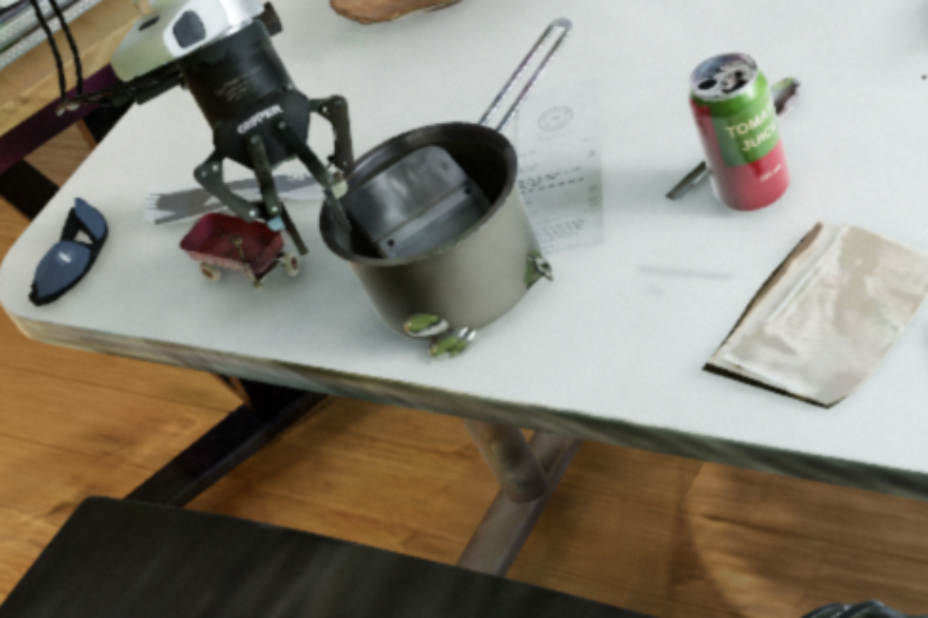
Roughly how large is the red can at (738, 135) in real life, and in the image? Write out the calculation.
True span ≈ 12.9 cm
Opposite edges: (718, 55), (757, 208)
Apparent span = √((757 - 718)² + (208 - 55)²) = 158 px
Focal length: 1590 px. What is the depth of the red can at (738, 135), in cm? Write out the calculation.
Distance = focal length · true span / apparent span = 1590 · 12.9 / 158 = 129.8 cm
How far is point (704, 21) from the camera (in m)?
1.534
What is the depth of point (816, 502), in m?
2.067
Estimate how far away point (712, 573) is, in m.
2.044
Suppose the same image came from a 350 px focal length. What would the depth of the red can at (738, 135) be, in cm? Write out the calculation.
Distance = focal length · true span / apparent span = 350 · 12.9 / 158 = 28.6 cm
